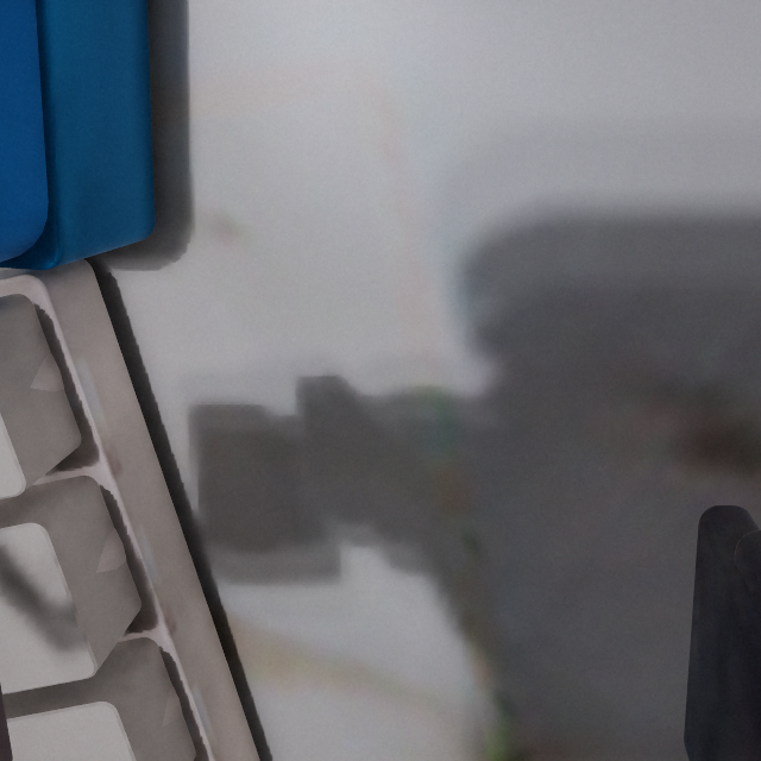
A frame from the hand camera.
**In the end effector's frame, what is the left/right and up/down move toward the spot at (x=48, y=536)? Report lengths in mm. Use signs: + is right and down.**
-53, 17

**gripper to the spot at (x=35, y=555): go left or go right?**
left

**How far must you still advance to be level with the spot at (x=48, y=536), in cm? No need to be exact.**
5

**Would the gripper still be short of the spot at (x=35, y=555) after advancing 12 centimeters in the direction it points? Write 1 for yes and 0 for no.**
0

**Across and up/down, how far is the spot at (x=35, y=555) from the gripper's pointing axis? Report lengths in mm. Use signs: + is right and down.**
-55, 20

